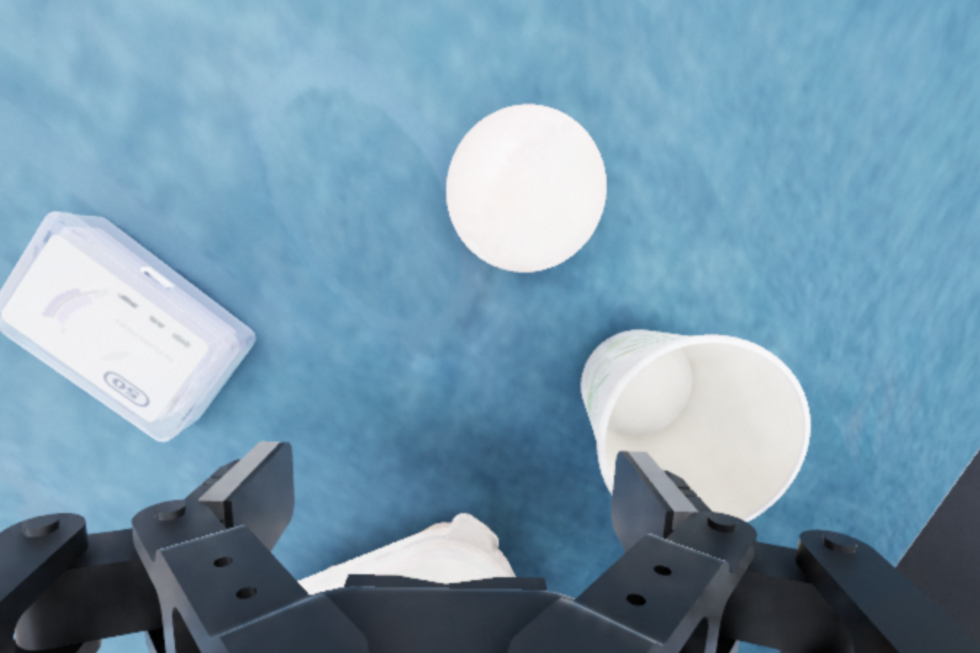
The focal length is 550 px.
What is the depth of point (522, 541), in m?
0.289
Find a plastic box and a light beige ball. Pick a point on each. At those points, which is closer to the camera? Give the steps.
Plastic box: pixel (91, 279), depth ≈ 22.4 cm
Light beige ball: pixel (547, 194), depth ≈ 19.2 cm
Compare the depths: 19.2 < 22.4
Closer: light beige ball
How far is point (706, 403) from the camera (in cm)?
25.3
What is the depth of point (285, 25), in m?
0.232
